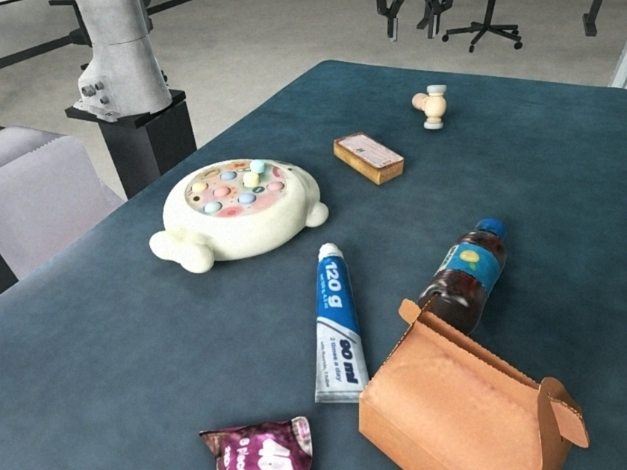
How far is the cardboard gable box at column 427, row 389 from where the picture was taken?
Roughly 286 millimetres
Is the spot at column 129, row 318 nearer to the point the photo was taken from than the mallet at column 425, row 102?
Yes
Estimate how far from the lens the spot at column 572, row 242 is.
Roughly 516 millimetres
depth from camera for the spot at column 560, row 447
Roughly 246 millimetres
